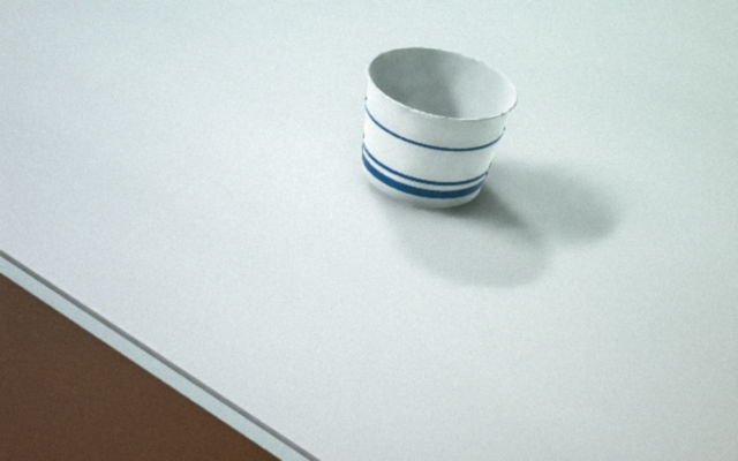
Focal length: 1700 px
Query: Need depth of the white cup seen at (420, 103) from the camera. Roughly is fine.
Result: 86 centimeters
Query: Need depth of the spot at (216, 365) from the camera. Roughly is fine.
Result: 69 centimeters
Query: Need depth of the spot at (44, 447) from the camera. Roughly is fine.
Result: 62 centimeters
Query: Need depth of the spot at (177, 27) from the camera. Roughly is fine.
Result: 94 centimeters
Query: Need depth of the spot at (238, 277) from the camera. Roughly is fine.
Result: 75 centimeters
